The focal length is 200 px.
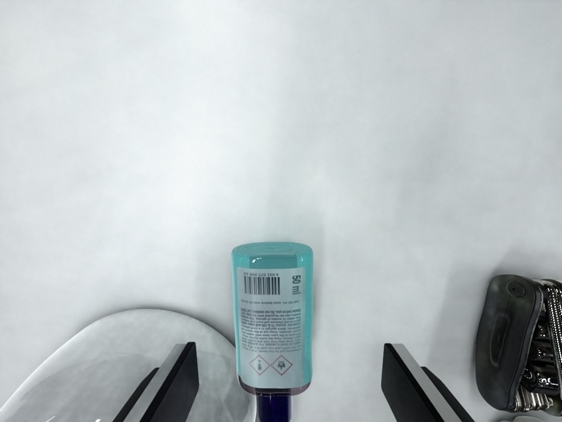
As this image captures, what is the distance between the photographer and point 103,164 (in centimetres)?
12.8

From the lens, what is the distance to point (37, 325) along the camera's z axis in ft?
0.467

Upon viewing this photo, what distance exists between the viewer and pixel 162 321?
12.9cm

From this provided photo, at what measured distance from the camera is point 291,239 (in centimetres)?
13.5

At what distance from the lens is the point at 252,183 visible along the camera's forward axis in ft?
0.428

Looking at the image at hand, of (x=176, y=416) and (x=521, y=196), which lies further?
(x=521, y=196)

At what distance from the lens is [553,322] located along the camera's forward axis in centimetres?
11.4

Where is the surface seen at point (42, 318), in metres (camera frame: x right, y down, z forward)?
(-0.169, 0.076, 0.142)

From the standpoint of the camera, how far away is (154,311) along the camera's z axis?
13.6cm

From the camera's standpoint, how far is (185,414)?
69mm

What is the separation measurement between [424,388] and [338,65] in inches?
6.12

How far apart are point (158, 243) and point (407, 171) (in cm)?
17.3

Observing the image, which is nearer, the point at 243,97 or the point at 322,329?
the point at 243,97

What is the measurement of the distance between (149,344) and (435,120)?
0.721 feet

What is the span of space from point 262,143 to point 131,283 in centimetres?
13.2

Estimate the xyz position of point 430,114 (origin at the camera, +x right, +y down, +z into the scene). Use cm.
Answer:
(9.4, -6.1, 12.6)

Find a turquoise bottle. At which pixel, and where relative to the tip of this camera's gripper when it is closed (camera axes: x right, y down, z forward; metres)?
(286,295), offset (-0.001, -0.014, 0.018)

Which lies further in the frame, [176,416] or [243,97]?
[243,97]
